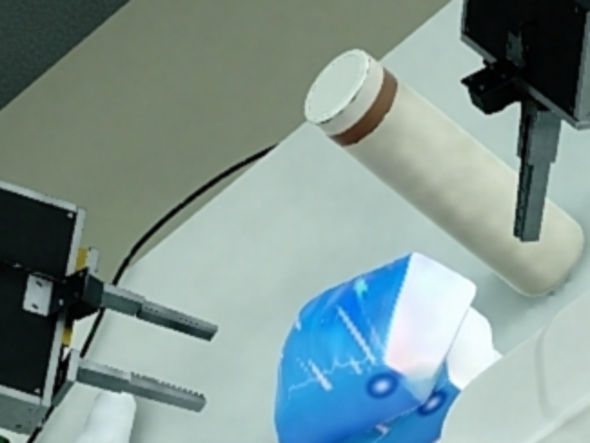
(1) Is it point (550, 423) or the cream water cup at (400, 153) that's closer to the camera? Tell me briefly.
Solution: Point (550, 423), by the look of it.
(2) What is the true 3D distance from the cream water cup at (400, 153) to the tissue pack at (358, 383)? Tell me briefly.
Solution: My estimate is 0.19 meters.
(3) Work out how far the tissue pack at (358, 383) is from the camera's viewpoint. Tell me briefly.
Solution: Maybe 2.91 meters.
